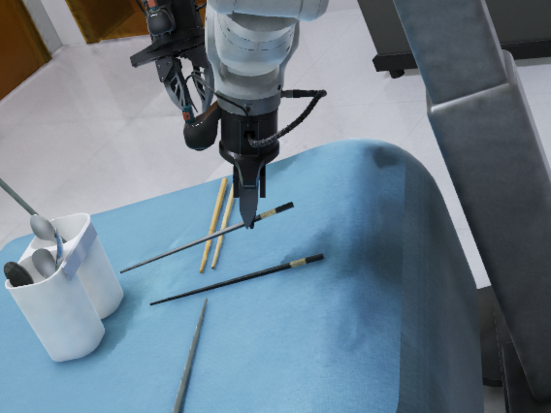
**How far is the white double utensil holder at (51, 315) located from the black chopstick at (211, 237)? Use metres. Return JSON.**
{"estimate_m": 0.22}

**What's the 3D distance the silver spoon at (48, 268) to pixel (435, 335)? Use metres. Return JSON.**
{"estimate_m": 0.49}

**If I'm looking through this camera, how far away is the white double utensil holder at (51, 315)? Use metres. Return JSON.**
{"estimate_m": 1.63}

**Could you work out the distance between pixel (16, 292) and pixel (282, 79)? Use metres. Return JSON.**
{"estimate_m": 0.42}

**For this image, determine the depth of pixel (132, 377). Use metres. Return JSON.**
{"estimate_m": 1.58}

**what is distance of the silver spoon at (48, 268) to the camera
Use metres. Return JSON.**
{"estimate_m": 1.67}

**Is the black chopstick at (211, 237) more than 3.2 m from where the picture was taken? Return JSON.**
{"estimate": false}

